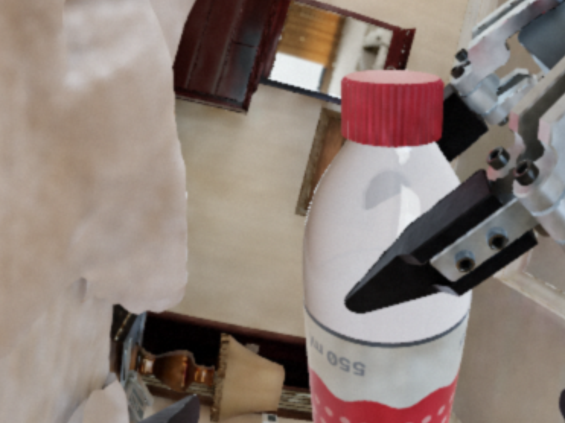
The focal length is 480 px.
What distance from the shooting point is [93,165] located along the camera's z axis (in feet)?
1.435

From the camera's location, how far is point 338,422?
17.2cm

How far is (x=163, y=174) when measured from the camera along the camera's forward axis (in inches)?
22.25

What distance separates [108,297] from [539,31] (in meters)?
1.431

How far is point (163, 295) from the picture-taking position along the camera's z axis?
1.279 m

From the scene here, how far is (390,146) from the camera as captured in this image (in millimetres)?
135

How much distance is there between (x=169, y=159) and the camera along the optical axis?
1.829 ft

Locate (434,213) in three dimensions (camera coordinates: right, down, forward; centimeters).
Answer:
(3.8, 0.0, 11.6)

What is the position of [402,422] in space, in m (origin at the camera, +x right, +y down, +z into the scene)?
(0.044, 0.078, 0.161)

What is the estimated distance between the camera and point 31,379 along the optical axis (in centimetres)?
81.9

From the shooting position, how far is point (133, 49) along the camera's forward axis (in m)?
0.381

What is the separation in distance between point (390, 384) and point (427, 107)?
0.092 meters

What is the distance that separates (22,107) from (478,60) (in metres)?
0.284

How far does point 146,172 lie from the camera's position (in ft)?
1.710

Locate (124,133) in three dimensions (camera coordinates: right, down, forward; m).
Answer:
(-0.154, -0.076, 0.442)
